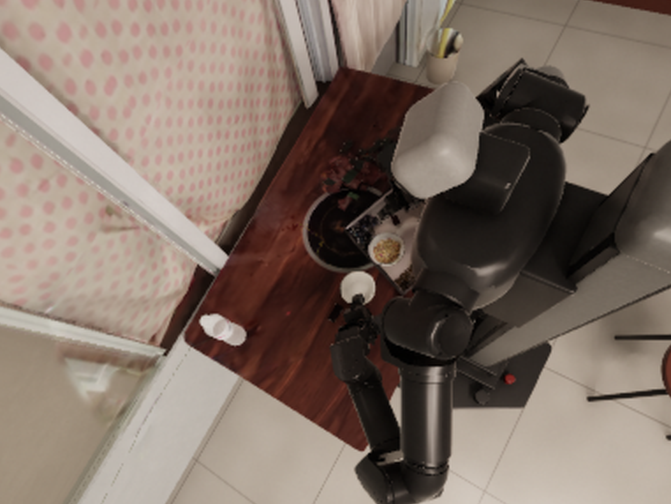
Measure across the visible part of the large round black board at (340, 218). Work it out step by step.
True size ≈ 29.8 cm
Edges: (334, 271), (345, 188)
Apparent size = √((345 - 334)² + (271 - 188)²) = 84 px
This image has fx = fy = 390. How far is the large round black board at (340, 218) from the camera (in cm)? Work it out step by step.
Distance = focal length · true size / apparent size = 390 · 29.8 / 84 = 138.4 cm
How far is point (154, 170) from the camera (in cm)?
102.3
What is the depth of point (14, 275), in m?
0.830
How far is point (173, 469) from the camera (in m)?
1.851
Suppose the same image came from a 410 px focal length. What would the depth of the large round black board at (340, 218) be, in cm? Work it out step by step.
Distance = focal length · true size / apparent size = 410 · 29.8 / 84 = 145.5 cm
